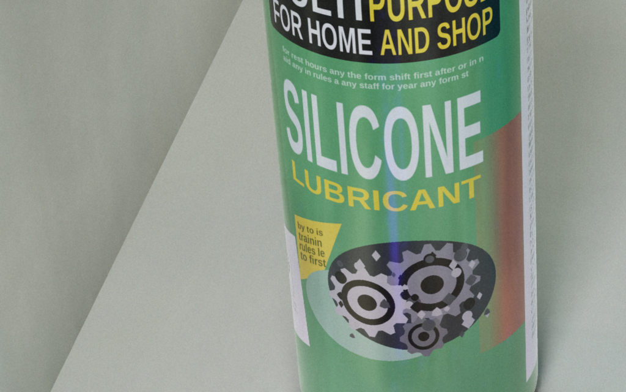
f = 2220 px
Input: How far from the camera would you say the spot at (x=348, y=286) is in centimeters? Answer in a sentence.
Output: The spot at (x=348, y=286) is at a depth of 55.8cm.
Input: How far from the camera would you say the spot at (x=90, y=90) is in centimeters? Answer in a sentence.
Output: The spot at (x=90, y=90) is at a depth of 63.6cm.
Input: How far from the camera would you say the spot at (x=480, y=284) is in centimeters? Answer in a sentence.
Output: The spot at (x=480, y=284) is at a depth of 55.8cm.
Input: How far from the camera would you say the spot at (x=271, y=149) is in centimeters? Answer in a sentence.
Output: The spot at (x=271, y=149) is at a depth of 71.3cm.
Input: How far from the camera would you say the spot at (x=257, y=270) is in centimeters? Answer in a sentence.
Output: The spot at (x=257, y=270) is at a depth of 66.1cm.
Input: How far from the camera would you say the spot at (x=276, y=214) is in centimeters? Answer in a sentence.
Output: The spot at (x=276, y=214) is at a depth of 68.4cm.
Input: What's the camera's distance to the spot at (x=460, y=18) in centimeters? Answer in a sentence.
Output: From the lens, the spot at (x=460, y=18) is about 51.1cm away.
